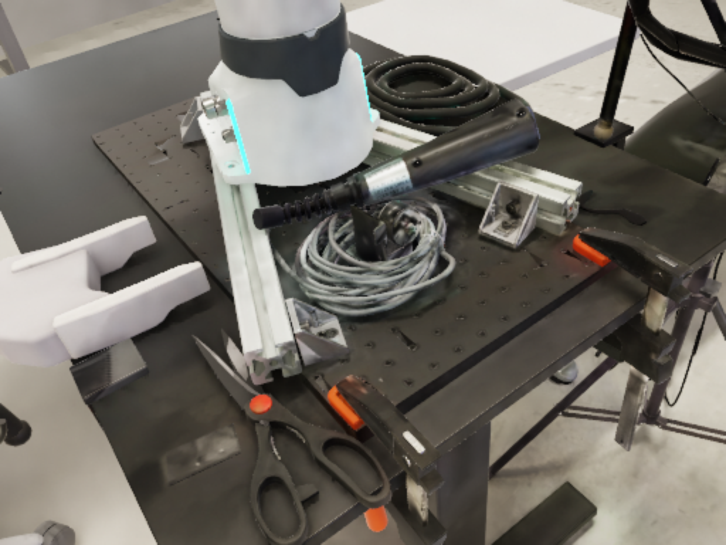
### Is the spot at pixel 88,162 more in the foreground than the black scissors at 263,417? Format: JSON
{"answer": false}

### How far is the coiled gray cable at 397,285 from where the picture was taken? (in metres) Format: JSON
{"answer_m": 0.530}

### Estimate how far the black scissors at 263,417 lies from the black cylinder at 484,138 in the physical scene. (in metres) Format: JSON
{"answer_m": 0.313}

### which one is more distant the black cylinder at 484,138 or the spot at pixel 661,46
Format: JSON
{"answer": "black cylinder at 484,138"}

